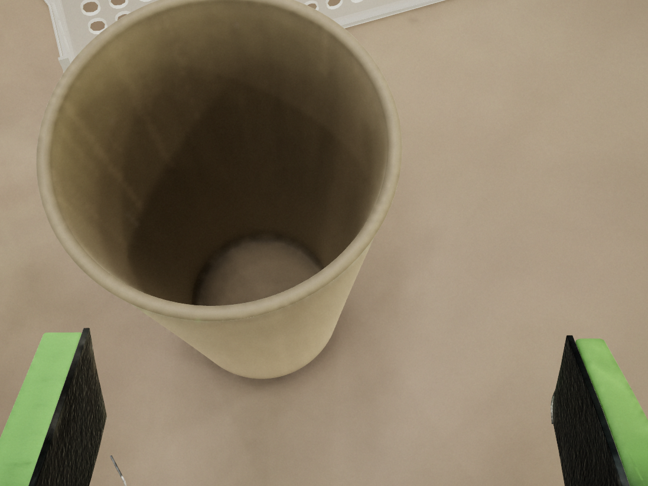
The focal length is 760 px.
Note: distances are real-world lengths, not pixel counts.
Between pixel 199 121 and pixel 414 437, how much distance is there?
159mm

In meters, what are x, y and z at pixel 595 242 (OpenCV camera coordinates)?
(0.121, 0.000, 0.343)

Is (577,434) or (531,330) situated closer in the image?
(577,434)

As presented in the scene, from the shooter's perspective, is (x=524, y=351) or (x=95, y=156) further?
(x=524, y=351)

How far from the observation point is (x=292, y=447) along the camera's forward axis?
0.313 metres

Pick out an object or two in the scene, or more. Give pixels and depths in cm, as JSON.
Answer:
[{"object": "brown cup", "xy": [182, 123], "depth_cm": 24.1}]

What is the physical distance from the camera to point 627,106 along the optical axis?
0.366 metres

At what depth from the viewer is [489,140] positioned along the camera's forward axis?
35.9 cm

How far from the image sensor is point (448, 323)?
33.0cm

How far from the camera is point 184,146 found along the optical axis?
0.252 meters

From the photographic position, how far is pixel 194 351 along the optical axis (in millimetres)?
326

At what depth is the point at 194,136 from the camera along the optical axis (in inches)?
9.86

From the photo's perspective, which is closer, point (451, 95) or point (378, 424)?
point (378, 424)

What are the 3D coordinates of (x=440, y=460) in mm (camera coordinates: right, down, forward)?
(48, 89, 312)

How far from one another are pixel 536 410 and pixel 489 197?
9.7 cm

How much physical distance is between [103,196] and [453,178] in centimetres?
18.4

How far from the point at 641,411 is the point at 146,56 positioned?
15.2cm

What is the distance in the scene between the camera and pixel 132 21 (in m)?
0.194
